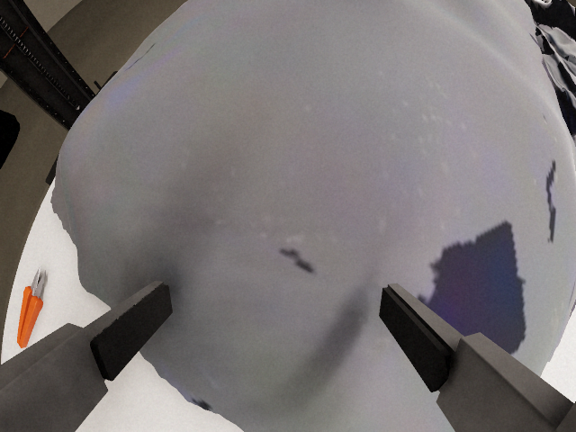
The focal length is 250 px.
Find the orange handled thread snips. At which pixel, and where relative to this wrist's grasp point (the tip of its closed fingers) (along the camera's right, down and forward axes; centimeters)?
[25, 320], offset (-24.6, 6.8, 4.1)

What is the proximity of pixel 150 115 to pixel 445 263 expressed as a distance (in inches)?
6.84

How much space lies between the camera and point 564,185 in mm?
103

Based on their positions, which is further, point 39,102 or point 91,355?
point 39,102

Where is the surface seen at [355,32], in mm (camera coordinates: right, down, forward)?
(39, -108, 117)

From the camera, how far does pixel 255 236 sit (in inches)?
4.44

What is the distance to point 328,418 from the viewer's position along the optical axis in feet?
0.293

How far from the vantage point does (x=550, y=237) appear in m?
0.102

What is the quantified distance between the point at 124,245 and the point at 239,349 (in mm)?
72

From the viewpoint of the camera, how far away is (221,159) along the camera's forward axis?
0.115 metres

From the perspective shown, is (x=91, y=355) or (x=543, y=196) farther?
(x=543, y=196)

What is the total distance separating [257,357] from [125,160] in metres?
0.120

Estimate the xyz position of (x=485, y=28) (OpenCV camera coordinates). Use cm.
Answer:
(21.1, -20.0, 15.3)

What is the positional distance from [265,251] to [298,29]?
127 mm

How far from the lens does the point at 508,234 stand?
10.5cm

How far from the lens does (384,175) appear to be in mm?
109

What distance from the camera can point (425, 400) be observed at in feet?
0.309
